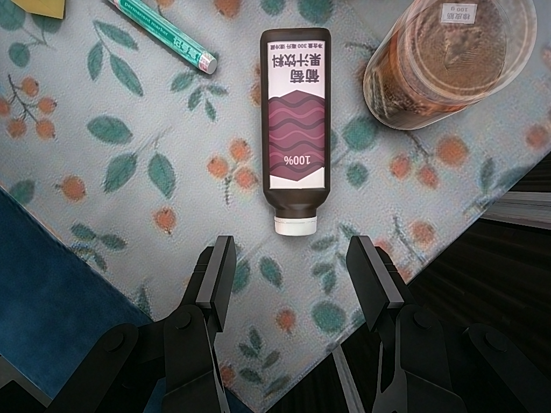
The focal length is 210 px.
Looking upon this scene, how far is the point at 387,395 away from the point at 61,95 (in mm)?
326

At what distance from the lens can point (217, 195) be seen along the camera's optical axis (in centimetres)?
21.3

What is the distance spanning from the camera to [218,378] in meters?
0.072

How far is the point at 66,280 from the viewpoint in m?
0.224

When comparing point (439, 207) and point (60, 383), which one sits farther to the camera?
point (60, 383)

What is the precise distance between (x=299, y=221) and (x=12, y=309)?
0.321 m

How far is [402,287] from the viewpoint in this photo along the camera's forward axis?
84mm

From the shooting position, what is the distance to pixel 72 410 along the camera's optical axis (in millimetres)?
51

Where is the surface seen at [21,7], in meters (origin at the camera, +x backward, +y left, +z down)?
(-0.194, 0.231, -0.182)

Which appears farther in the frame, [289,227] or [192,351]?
[289,227]

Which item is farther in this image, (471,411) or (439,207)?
(439,207)

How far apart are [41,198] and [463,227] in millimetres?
422

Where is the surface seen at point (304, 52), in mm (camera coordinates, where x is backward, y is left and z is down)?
(-157, -21, -114)

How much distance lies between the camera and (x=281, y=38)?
157 mm

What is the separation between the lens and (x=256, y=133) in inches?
8.15

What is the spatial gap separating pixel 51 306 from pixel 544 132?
1.715 feet

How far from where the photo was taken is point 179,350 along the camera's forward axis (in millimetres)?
62
